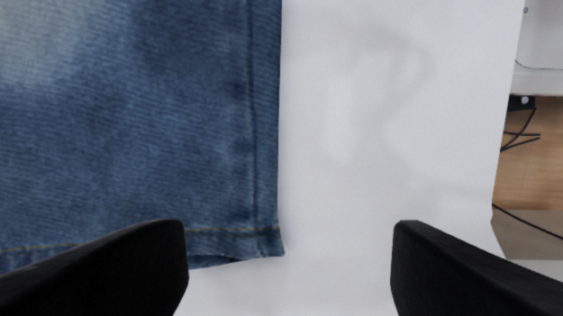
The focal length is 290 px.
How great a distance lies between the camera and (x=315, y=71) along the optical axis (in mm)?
128

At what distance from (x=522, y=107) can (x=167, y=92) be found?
993 millimetres

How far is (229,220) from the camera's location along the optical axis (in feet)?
0.445

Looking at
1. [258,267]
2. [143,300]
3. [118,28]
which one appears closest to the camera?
[143,300]

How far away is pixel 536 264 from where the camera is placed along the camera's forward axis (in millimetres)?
519

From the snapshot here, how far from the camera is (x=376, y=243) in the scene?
145 mm

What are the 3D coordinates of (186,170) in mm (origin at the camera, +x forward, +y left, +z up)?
(138, 43, -6)

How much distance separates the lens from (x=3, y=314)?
0.036 metres

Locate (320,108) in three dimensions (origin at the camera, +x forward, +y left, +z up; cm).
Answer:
(13.2, -1.8, 2.3)

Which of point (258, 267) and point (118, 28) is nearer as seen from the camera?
point (118, 28)

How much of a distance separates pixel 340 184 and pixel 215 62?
3.10 inches

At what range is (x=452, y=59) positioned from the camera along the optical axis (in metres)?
0.124

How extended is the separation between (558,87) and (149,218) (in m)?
0.614

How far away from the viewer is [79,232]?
0.478 ft

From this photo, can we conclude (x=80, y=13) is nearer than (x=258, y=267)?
Yes

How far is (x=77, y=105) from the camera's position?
0.132 meters

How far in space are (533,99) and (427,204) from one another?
0.927 metres

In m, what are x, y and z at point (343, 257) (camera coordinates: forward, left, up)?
(0.147, -0.032, -0.051)

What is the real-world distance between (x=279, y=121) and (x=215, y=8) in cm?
5.3

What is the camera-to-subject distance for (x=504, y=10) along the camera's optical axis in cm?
11.8

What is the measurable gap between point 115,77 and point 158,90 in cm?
1.7

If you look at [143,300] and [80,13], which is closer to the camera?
[143,300]

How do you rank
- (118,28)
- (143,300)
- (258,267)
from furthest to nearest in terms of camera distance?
(258,267) > (118,28) > (143,300)
